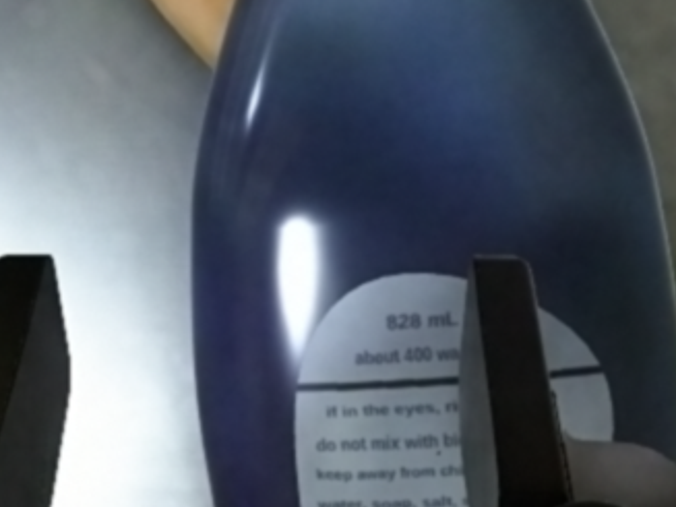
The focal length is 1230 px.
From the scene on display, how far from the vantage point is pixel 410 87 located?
24.7 cm

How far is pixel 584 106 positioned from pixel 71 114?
0.136 metres

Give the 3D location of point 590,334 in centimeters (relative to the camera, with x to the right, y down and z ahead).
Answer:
(5.3, 1.7, 25.8)

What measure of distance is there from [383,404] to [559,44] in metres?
0.084

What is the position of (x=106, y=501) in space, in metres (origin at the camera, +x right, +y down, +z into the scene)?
(-0.064, 0.069, 0.341)

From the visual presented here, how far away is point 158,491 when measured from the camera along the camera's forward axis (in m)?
0.341

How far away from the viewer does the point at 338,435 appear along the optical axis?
0.269 meters

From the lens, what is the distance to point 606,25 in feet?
1.023

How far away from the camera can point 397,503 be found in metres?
0.272

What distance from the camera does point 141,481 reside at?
0.340m

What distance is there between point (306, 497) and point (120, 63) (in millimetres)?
120

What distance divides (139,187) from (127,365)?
0.049 metres

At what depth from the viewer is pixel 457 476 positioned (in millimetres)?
269

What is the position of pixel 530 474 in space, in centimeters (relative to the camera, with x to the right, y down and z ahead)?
(1.8, 2.1, 11.6)

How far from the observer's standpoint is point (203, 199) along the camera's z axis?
0.264 meters

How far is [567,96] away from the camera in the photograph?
0.246m
